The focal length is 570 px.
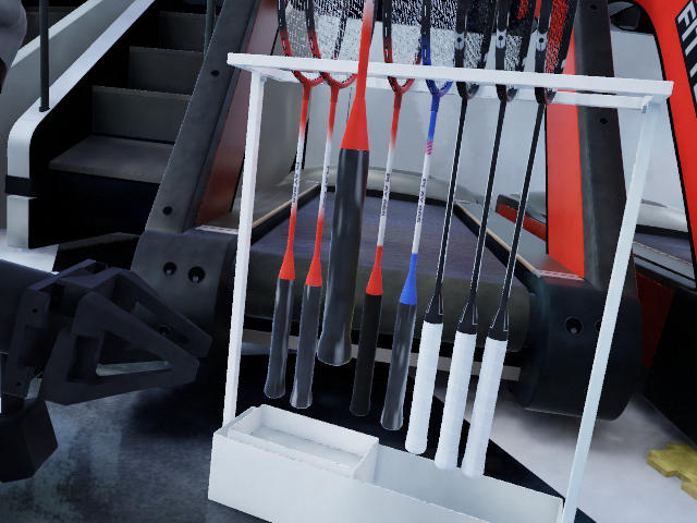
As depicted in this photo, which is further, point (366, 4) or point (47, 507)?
point (47, 507)

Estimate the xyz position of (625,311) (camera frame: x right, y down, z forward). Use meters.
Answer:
(0.493, 0.088, 1.021)

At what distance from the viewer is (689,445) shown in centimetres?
115.7

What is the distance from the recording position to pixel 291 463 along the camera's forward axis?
0.731 meters

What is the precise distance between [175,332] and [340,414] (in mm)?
344

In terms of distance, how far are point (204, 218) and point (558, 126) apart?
0.891 meters

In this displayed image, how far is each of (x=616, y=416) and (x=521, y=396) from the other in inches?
6.72

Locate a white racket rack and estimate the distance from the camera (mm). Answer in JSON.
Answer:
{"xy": [395, 471], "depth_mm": 790}

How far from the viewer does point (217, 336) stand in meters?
1.067

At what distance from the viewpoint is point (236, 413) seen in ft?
3.440

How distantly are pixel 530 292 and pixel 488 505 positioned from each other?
506 millimetres

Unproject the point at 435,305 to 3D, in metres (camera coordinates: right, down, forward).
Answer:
(0.103, 0.052, 0.681)

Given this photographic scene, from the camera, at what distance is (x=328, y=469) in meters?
0.716

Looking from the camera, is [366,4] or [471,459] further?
[471,459]

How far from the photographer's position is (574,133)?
1299 millimetres

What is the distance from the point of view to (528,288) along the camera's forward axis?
45.88 inches

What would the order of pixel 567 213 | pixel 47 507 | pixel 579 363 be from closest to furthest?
pixel 47 507, pixel 579 363, pixel 567 213

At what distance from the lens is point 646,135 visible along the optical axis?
1.898 ft
